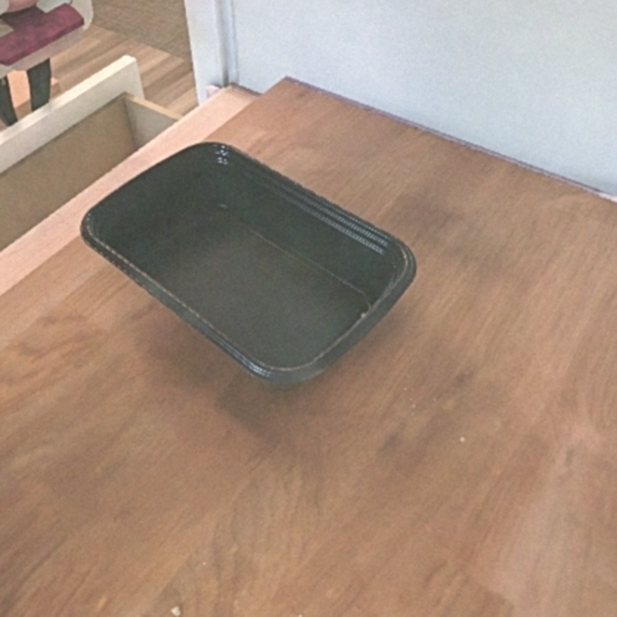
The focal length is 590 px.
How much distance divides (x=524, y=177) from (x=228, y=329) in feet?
0.986

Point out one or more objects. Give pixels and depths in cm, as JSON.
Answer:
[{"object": "black container", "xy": [313, 293], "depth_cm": 43.7}]

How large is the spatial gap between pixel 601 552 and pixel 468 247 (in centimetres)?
23.3

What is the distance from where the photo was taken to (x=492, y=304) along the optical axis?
43.8 cm

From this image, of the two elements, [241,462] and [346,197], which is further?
[346,197]

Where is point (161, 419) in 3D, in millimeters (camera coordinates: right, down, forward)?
(-95, 72, 372)

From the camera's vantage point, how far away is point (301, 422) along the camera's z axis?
37.4cm

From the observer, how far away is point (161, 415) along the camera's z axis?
1.227 ft

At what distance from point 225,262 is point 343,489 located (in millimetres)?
198

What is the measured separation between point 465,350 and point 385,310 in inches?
3.14

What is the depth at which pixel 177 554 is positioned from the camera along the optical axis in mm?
322

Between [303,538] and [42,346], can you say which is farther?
[42,346]

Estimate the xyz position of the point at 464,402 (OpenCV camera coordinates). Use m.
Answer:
(0.100, 0.060, 0.387)

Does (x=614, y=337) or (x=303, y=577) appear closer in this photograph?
(x=303, y=577)

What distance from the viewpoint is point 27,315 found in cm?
42.1

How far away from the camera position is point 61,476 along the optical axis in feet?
1.137

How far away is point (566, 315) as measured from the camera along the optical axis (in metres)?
0.433

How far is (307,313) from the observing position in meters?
0.425
